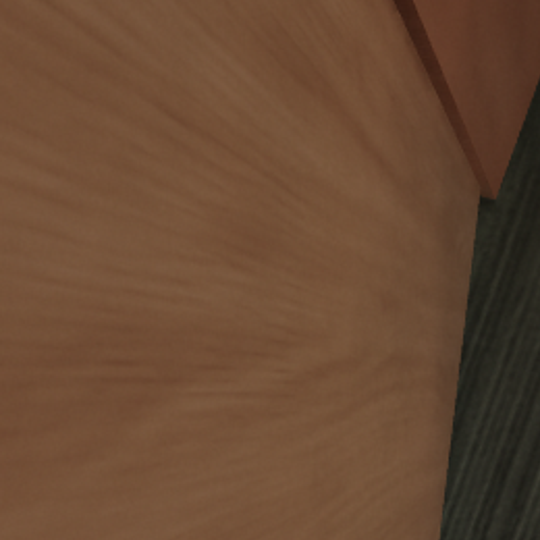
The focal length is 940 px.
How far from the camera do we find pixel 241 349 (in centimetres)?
29.2

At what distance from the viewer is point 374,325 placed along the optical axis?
490 millimetres

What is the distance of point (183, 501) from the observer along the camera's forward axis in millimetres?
255

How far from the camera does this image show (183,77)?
233 millimetres

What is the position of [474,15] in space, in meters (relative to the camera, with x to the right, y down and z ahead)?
(0.118, -0.149, 0.595)

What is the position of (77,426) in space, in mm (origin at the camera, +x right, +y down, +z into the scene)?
(-41, 33, 193)

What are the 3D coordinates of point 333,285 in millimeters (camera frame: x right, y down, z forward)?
(25, 7, 398)

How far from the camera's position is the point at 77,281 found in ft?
0.619

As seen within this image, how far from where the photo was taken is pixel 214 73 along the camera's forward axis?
0.252 metres

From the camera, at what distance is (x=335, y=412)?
0.423 meters

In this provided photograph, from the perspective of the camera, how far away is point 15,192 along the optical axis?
0.164 metres

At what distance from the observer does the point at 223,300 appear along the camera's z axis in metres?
0.272
